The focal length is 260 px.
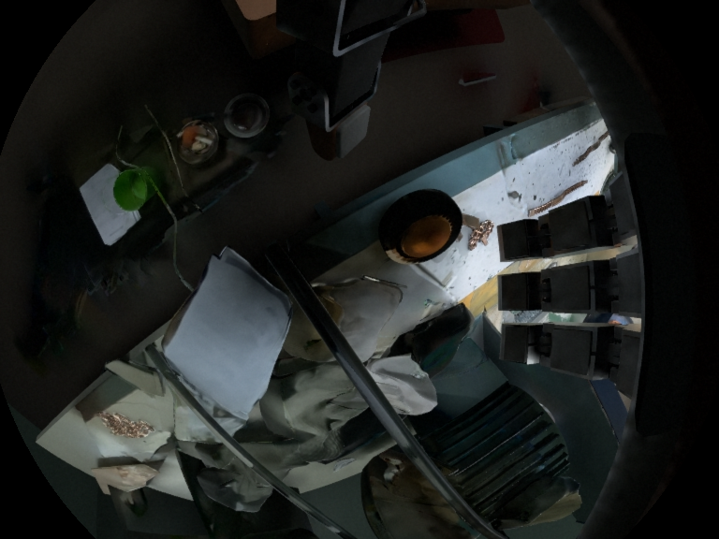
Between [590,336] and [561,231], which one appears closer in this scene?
[590,336]

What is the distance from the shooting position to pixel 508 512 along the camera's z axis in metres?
0.155

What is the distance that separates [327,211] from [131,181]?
0.461 meters

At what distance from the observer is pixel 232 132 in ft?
1.365

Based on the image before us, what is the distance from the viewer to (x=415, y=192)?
0.615 feet

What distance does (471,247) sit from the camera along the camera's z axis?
0.862 ft

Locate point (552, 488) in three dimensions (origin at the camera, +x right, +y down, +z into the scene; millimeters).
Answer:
(198, 224, 144)

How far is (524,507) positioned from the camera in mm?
145

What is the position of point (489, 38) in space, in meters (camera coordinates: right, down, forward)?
(0.382, -0.679, 0.480)

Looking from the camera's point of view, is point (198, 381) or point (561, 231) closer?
point (561, 231)

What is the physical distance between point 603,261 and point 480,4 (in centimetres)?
54.0

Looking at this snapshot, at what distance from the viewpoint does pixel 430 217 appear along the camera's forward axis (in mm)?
189

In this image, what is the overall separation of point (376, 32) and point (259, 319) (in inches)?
7.23

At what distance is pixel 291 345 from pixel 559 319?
2.329 feet

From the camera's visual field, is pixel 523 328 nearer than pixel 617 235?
No

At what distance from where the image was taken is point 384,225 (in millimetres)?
197

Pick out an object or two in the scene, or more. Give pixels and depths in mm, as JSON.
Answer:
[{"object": "bowl", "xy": [254, 109], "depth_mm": 440}, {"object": "small black wheel", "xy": [419, 225], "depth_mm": 191}]

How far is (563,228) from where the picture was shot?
128 mm
